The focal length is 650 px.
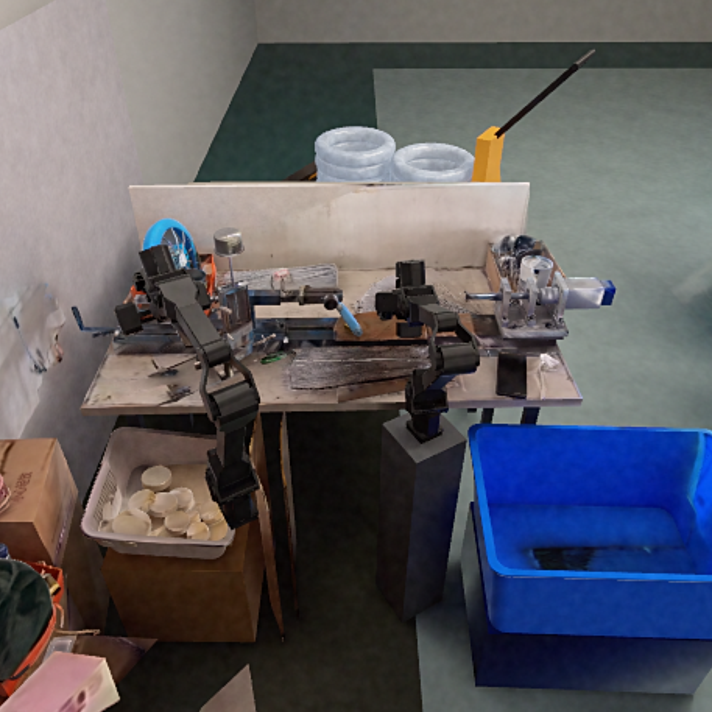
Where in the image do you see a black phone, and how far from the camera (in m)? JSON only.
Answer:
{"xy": [516, 370], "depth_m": 1.660}

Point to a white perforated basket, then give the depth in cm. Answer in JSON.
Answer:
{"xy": [106, 502], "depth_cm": 159.9}

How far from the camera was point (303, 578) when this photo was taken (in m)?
1.97

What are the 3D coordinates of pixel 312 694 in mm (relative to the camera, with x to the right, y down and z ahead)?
(-114, 880, 1717)

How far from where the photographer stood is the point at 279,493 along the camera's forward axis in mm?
2221

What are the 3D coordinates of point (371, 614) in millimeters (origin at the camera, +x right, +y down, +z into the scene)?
(44, 741, 1887)

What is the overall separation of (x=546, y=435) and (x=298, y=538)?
862 mm

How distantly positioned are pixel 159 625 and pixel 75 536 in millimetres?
340

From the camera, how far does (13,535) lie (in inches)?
55.62

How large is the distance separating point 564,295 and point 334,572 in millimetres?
1062

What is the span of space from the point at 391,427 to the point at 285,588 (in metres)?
0.74

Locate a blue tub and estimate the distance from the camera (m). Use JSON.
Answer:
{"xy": [639, 563], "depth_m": 1.710}

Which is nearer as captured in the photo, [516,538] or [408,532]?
[408,532]

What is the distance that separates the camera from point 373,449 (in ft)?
7.80

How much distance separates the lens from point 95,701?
1.09m

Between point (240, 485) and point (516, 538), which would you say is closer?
point (240, 485)

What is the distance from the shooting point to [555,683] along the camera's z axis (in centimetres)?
171.1

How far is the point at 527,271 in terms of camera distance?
1.77 metres

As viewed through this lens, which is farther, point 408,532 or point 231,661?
point 231,661

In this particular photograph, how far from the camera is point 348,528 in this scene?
211.2 cm
